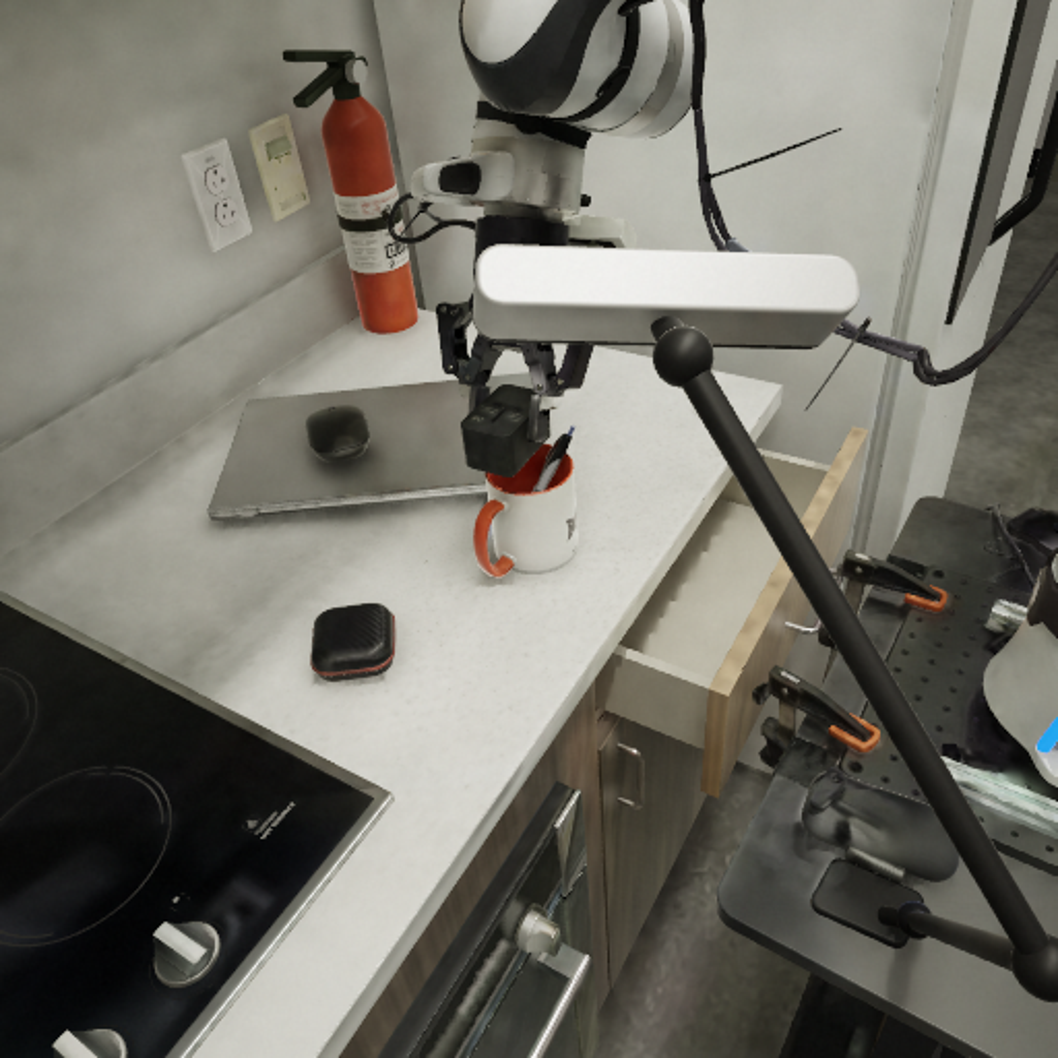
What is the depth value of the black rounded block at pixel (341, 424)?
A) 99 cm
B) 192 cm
A
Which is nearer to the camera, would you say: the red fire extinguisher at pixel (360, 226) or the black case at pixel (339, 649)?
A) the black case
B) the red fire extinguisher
A
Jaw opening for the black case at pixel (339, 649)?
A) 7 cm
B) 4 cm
A
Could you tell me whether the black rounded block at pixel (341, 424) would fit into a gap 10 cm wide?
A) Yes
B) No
A
